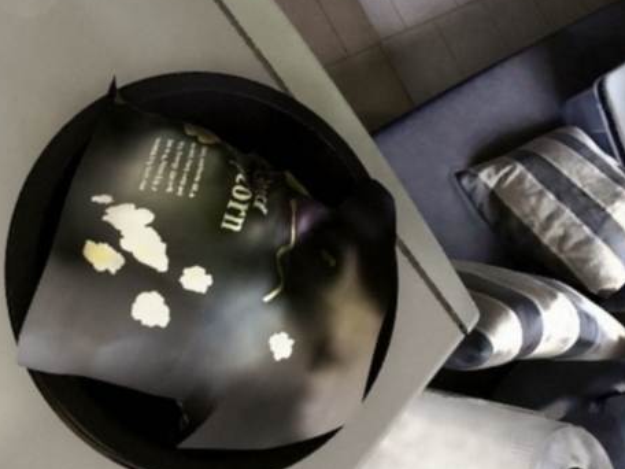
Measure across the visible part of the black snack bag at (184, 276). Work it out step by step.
Physical size ≈ 13.9 cm
Edges: (57, 226), (374, 352)
Size in the image = √((374 − 57)² + (352 − 226)²) = 341 px
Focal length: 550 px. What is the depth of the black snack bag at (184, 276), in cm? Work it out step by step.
Distance = focal length × physical size / size in the image = 550 × 13.9 / 341 = 22.4 cm
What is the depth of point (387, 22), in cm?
205.1
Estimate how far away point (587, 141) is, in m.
1.464
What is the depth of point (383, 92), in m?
1.967
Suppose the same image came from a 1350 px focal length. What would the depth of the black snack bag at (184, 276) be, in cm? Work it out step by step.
Distance = focal length × physical size / size in the image = 1350 × 13.9 / 341 = 55.0 cm
